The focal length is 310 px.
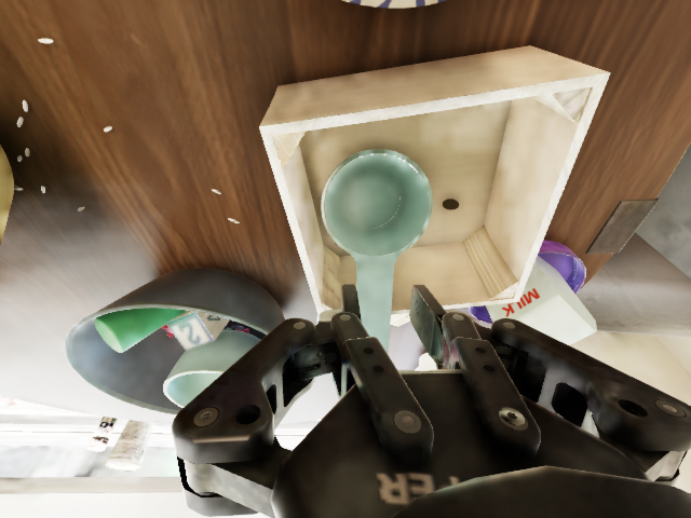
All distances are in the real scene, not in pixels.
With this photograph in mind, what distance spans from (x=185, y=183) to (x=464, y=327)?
19.1cm

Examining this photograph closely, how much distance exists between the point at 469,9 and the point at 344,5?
2.33 inches

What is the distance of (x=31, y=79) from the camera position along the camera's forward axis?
160mm

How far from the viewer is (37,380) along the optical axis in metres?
0.38

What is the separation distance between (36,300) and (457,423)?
14.46 inches

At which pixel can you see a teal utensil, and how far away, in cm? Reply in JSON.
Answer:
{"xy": [390, 192], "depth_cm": 20.0}

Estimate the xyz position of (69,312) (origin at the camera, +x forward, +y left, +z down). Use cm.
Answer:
(28.9, 26.1, 5.1)

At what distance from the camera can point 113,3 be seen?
141mm

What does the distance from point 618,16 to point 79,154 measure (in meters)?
0.30

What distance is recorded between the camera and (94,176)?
198 millimetres

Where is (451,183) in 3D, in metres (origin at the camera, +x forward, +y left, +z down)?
(0.206, -0.071, -0.050)

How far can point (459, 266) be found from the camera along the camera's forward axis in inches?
8.78

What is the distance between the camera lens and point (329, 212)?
188 mm

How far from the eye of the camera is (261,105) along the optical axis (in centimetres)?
17.2

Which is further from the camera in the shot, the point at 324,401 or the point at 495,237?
the point at 324,401

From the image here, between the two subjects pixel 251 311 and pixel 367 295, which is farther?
pixel 251 311

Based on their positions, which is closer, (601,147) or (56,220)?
(601,147)

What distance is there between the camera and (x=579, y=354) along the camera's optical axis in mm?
104
